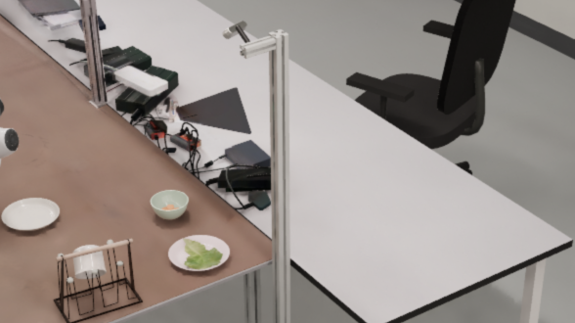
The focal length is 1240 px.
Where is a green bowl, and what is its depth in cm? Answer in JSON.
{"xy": [158, 199], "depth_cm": 396.3}
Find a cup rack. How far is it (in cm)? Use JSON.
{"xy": [68, 256], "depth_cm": 346.0}
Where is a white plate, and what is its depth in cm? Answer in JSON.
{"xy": [19, 211], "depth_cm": 400.6}
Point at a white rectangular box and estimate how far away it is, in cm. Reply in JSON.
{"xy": [130, 72], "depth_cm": 465.8}
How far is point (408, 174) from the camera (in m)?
4.120
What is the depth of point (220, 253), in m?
3.751
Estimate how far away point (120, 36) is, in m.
5.122
